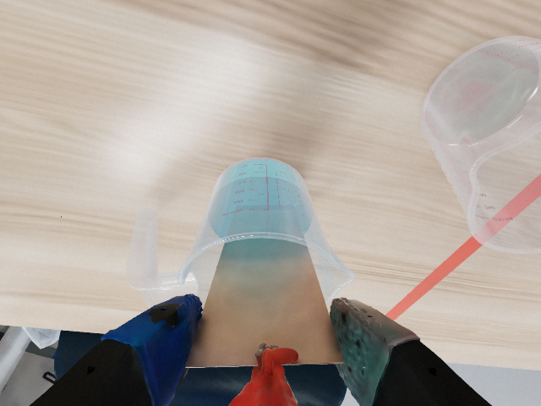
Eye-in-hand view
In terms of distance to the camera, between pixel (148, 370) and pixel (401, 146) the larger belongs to pixel (401, 146).
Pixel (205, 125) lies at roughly 0.20 meters from the camera.
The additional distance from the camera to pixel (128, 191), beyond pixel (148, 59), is 0.06 meters.
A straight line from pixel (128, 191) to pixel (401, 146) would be 0.21 meters long.
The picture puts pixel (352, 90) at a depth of 0.18 meters.
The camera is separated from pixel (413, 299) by 0.36 meters.
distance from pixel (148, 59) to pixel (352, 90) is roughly 0.12 meters
